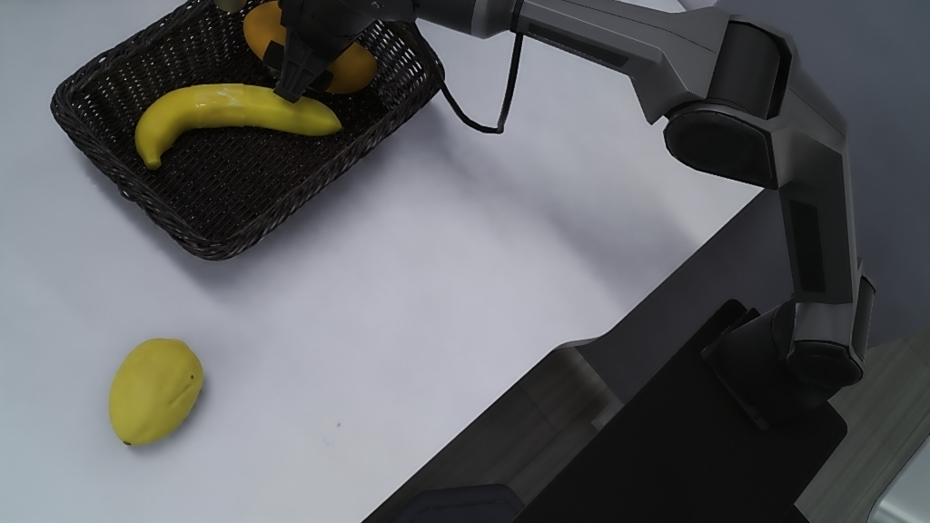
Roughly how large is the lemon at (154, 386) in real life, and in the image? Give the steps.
True span ≈ 8.6 cm
Endpoints: (126, 444), (179, 339)
Span in pixels = √((179 − 126)² + (444 − 339)²) = 118 px
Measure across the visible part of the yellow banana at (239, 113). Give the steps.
True span ≈ 15.5 cm
Endpoints: (135, 135), (314, 99)
Span in pixels = √((314 − 135)² + (135 − 99)²) = 183 px
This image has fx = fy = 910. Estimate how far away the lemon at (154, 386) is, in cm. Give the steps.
Distance from the camera = focal length × true span / span in pixels = 910 × 8.6 / 118 = 66.3 cm
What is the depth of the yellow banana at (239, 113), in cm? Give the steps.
Distance from the camera = focal length × true span / span in pixels = 910 × 15.5 / 183 = 77.1 cm
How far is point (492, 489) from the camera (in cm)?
141.7
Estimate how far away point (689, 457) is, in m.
0.844
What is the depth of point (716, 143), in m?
0.587
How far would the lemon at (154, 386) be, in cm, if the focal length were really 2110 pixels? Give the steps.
Distance from the camera = focal length × true span / span in pixels = 2110 × 8.6 / 118 = 153.8 cm
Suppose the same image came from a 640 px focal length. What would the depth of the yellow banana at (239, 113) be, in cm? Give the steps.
Distance from the camera = focal length × true span / span in pixels = 640 × 15.5 / 183 = 54.2 cm
